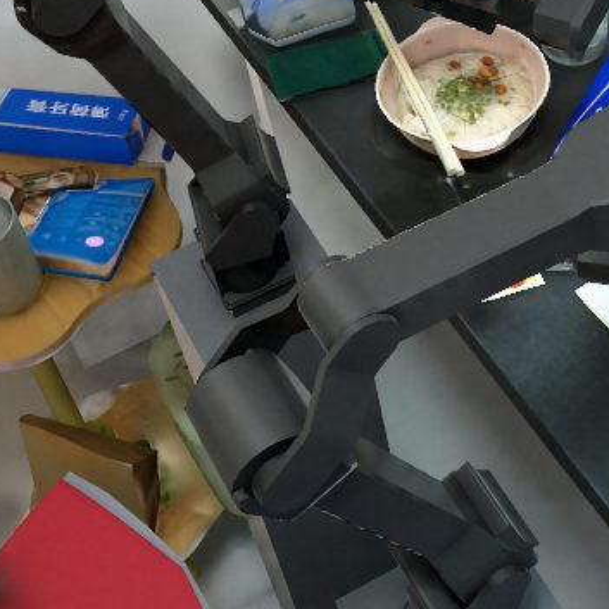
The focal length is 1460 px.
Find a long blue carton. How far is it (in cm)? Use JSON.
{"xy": [33, 125], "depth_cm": 156.6}
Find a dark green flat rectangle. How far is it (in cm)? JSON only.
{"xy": [364, 45], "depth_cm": 145.4}
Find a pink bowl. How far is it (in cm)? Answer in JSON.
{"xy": [442, 30], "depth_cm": 139.2}
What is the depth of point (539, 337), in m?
1.221
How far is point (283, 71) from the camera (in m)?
1.437
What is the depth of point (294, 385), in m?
0.765
